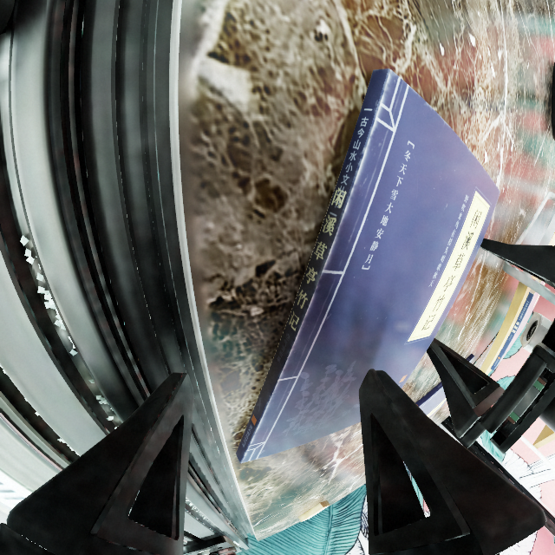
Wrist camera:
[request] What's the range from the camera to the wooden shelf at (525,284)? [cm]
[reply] 20.2
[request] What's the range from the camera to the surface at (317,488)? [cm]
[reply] 29.3
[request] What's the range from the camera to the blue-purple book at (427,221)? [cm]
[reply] 10.2
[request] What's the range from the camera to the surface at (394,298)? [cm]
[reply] 11.5
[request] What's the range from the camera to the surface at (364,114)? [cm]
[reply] 7.0
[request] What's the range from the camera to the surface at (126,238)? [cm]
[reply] 8.0
